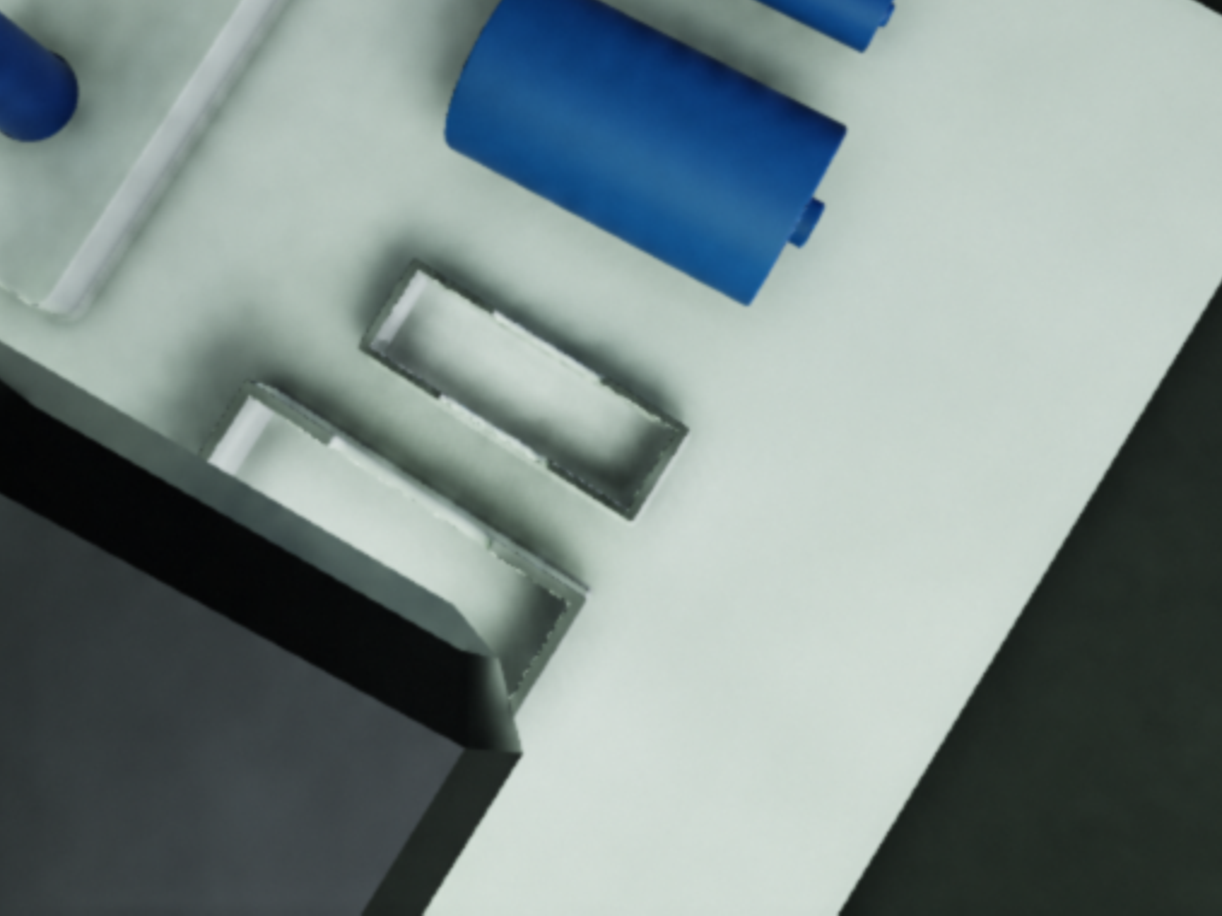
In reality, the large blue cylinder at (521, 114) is 0.032 m wide.
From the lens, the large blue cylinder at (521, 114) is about 0.224 m away.
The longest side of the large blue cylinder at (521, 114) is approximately 0.061 m.
